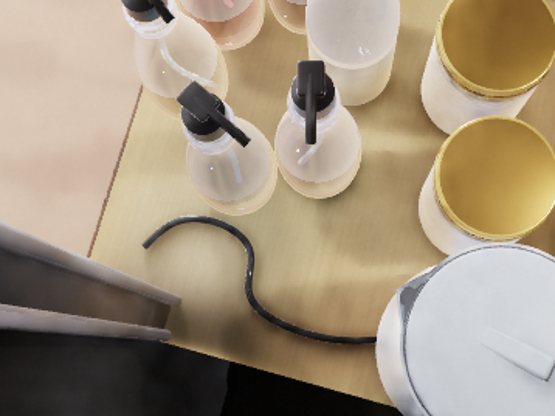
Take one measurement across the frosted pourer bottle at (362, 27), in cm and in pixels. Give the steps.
Physical size ≈ 6.8 cm
Opposite edges: (306, 27), (398, 27)
Size in the image = 398 - 306 = 92 px
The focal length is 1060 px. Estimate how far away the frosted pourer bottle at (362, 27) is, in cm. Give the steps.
Distance from the camera = focal length * physical size / size in the image = 1060 * 6.8 / 92 = 78.3 cm
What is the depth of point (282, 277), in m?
0.911
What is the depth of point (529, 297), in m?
0.664
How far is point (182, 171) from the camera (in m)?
0.934
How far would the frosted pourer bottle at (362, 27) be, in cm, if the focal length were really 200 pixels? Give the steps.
Distance from the camera = focal length * physical size / size in the image = 200 * 6.8 / 92 = 14.8 cm
